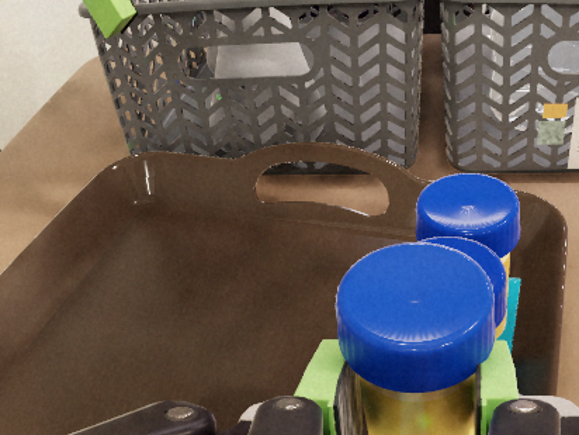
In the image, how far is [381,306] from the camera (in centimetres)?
13.7

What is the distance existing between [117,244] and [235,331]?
0.113 meters

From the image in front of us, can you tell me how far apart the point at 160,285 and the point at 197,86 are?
12.8 cm

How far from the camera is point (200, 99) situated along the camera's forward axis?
0.426 metres

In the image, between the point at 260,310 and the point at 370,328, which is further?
the point at 260,310

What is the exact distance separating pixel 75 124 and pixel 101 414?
323 mm

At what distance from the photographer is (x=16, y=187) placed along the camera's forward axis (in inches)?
19.24

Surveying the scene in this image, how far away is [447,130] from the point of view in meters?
0.420

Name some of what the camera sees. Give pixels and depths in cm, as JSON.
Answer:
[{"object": "grey plastic basket", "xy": [349, 51], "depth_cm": 38.7}]

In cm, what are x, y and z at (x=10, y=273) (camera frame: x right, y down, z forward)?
(-15.6, 3.2, 35.8)

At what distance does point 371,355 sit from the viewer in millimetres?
131

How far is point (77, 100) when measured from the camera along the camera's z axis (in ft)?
1.977

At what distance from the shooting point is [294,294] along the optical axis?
13.91 inches

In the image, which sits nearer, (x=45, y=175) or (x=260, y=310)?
(x=260, y=310)

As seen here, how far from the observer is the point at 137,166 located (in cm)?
44.1

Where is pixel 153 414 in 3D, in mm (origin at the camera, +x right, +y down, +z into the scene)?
(-24, 34, 113)

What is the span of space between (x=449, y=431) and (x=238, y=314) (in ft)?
0.683
